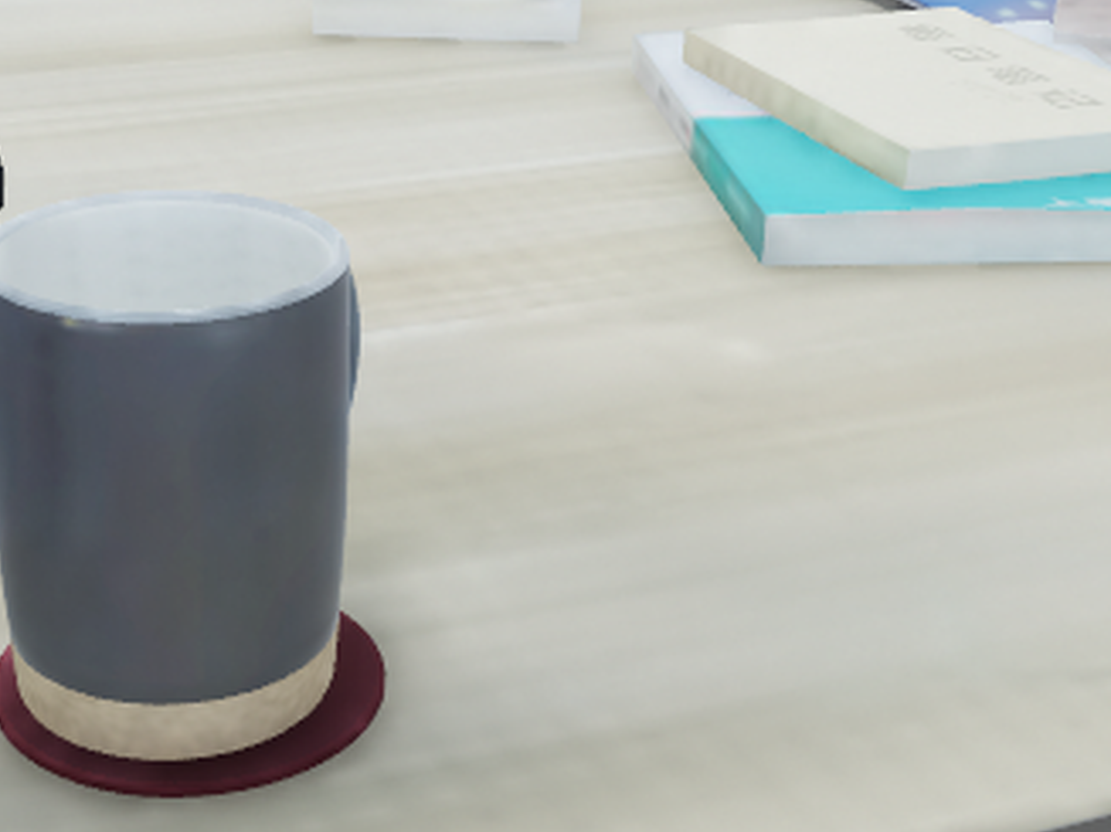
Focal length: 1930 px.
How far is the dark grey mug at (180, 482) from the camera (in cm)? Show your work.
True size ~ 12.8 cm
Edges: (158, 190), (201, 756)
Size in the image = sqrt((201 - 158)**2 + (756 - 190)**2) = 568 px
Distance = focal length * true size / size in the image = 1930 * 12.8 / 568 = 43.5 cm
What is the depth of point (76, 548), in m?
0.395
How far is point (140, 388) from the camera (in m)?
0.376
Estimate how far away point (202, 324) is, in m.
0.371
